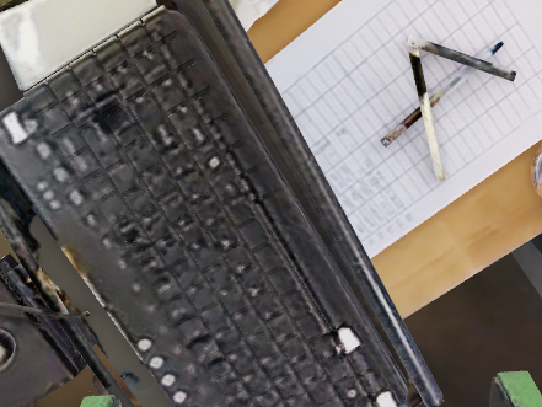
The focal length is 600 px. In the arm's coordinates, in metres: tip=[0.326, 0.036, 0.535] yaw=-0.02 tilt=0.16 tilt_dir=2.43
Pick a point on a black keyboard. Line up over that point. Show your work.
Black keyboard: at (111, 134)
Where the gripper would land: (352, 136)
Offset right in the picture: about -0.152 m
Offset up in the picture: about 0.035 m
Picture right, in the arm's axes = (cos(yaw), sin(yaw)) = (cos(-0.02), sin(-0.02)) = (1.000, -0.020)
Picture up, in the arm's axes = (-sin(yaw), cos(yaw)) = (0.020, 1.000)
Move = offset right * picture right + offset up * picture up = -0.152 * (1.000, -0.020) + 0.035 * (0.020, 1.000) = (-0.151, 0.038) m
Target = tip + move = (0.326, 0.036) + (-0.151, 0.038) = (0.175, 0.074) m
Length of the move = sqrt((-0.151)^2 + 0.038^2) = 0.156 m
Lined up before moving (within 0.02 m)? 0.156 >= 0.02, so no
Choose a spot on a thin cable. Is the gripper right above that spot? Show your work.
Thin cable: at (37, 311)
Where the gripper would land: (352, 136)
Offset right in the picture: about -0.224 m
Offset up in the picture: about -0.090 m
Picture right, in the arm's axes = (cos(yaw), sin(yaw)) = (cos(-0.02), sin(-0.02)) = (1.000, -0.020)
Picture up, in the arm's axes = (-sin(yaw), cos(yaw)) = (0.020, 1.000)
Move = offset right * picture right + offset up * picture up = -0.224 * (1.000, -0.020) + (-0.090) * (0.020, 1.000) = (-0.226, -0.086) m
Target = tip + move = (0.326, 0.036) + (-0.226, -0.086) = (0.100, -0.050) m
Length of the move = sqrt((-0.226)^2 + (-0.086)^2) = 0.242 m
Lined up (within 0.02 m)? 0.242 >= 0.02, so no
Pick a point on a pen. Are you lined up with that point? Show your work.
Pen: at (470, 60)
Where the gripper would land: (352, 136)
Offset right in the picture: about 0.106 m
Offset up in the picture: about 0.066 m
Picture right, in the arm's axes = (cos(yaw), sin(yaw)) = (cos(-0.02), sin(-0.02)) = (1.000, -0.020)
Picture up, in the arm's axes = (-sin(yaw), cos(yaw)) = (0.020, 1.000)
Move = offset right * picture right + offset up * picture up = 0.106 * (1.000, -0.020) + 0.066 * (0.020, 1.000) = (0.107, 0.064) m
Target = tip + move = (0.326, 0.036) + (0.107, 0.064) = (0.433, 0.100) m
Length of the move = sqrt(0.107^2 + 0.064^2) = 0.125 m
Lined up (within 0.02 m)? 0.125 >= 0.02, so no
